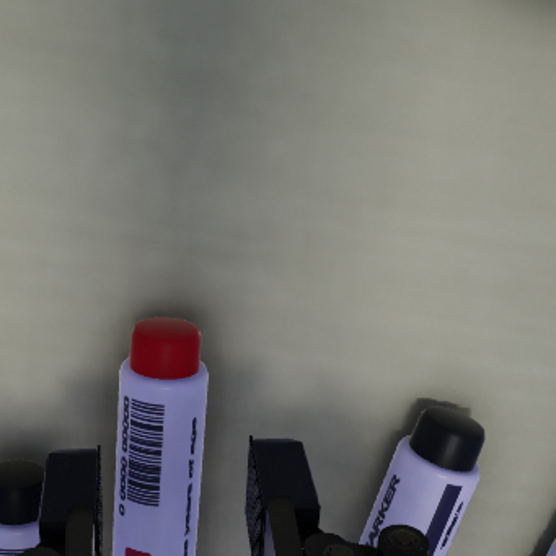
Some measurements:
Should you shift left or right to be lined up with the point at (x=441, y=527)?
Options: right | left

right

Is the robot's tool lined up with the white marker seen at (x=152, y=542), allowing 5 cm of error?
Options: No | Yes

Yes

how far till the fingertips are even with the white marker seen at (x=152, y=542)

13 mm

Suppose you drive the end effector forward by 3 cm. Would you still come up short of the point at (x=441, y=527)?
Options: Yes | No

No

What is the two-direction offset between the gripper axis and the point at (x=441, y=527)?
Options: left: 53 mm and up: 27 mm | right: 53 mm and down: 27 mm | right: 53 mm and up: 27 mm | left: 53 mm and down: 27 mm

right: 53 mm and down: 27 mm

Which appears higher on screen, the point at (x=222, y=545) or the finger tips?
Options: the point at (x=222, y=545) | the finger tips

the finger tips

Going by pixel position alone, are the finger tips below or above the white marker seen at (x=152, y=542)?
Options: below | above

above

